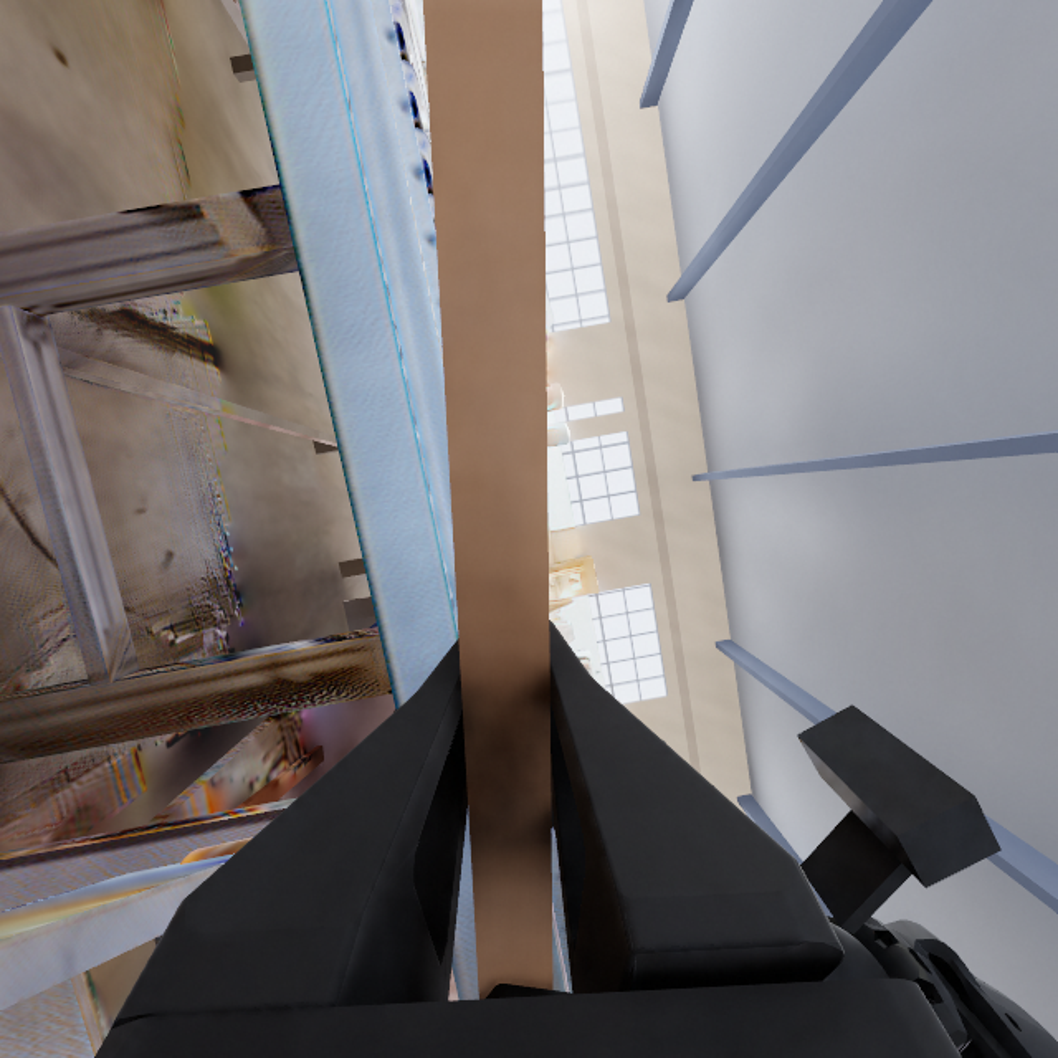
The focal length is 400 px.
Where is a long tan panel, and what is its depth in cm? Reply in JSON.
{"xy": [509, 604], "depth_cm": 7.8}
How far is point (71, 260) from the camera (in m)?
0.52
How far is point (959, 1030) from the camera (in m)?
0.13
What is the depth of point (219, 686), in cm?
58.2
